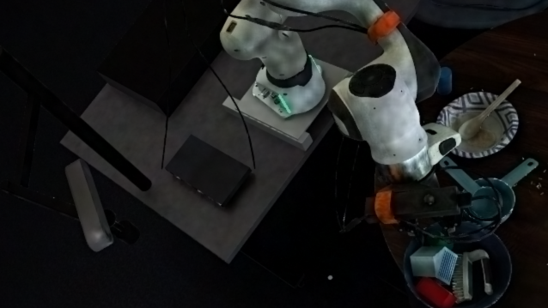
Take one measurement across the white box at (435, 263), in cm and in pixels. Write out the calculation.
True span ≈ 8.1 cm
Edges: (409, 257), (454, 268)
Apparent span = √((454 − 409)² + (268 − 257)²) = 46 px
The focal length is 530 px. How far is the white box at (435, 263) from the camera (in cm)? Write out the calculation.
Distance = focal length × true span ÷ apparent span = 530 × 8.1 ÷ 46 = 93.3 cm
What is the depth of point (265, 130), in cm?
158.7
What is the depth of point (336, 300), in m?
2.158
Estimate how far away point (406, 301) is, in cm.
205.0
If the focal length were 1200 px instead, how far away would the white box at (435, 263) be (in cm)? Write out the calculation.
Distance = focal length × true span ÷ apparent span = 1200 × 8.1 ÷ 46 = 211.3 cm
